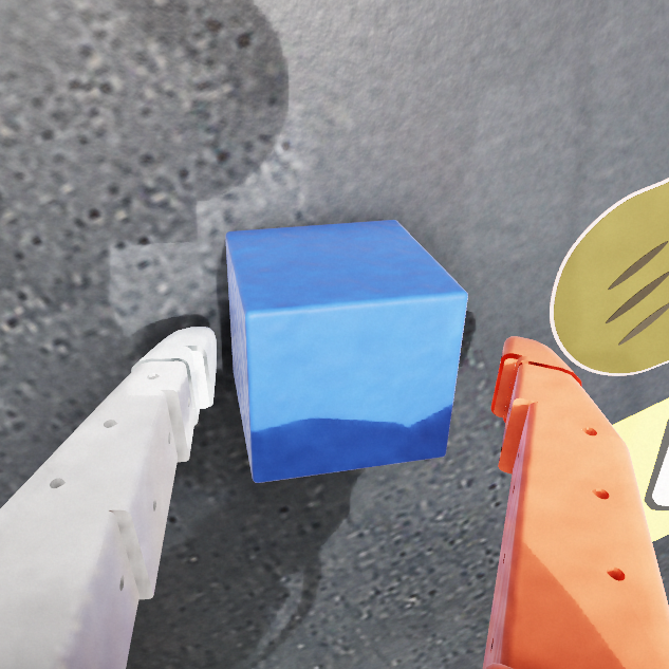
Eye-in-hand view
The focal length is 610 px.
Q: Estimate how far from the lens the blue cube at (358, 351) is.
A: 81 mm.
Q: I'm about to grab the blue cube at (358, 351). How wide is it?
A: 34 mm.
